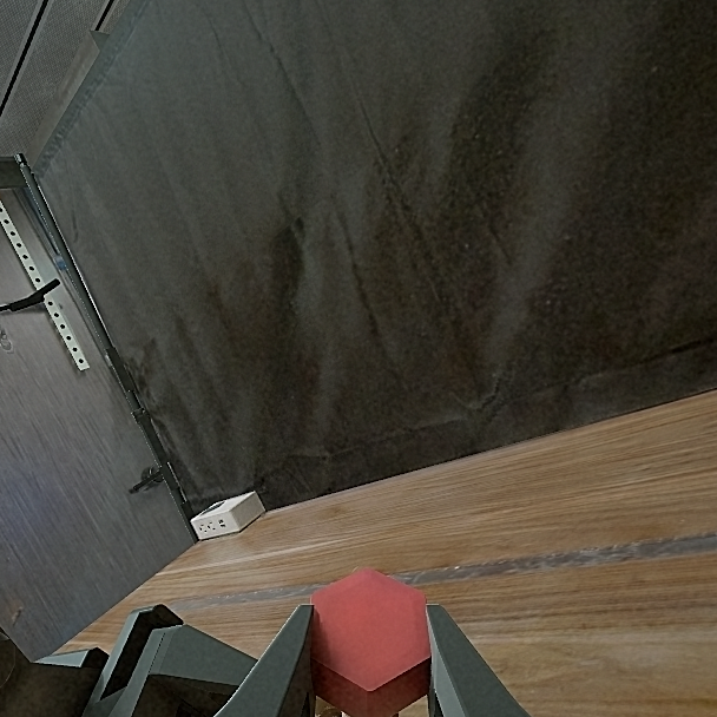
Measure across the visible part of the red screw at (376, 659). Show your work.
Real size ≈ 2.1 cm
Edge pixels: (310, 659), (431, 659)
Size in the image = 431 - 310 = 121 px
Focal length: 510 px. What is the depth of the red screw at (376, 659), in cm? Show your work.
Depth = focal length * real size / size in the image = 510 * 2.1 / 121 = 8.9 cm
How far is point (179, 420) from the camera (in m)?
1.106
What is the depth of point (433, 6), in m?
0.566
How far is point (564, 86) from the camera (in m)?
0.522
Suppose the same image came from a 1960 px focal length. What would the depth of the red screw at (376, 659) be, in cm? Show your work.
Depth = focal length * real size / size in the image = 1960 * 2.1 / 121 = 34.0 cm
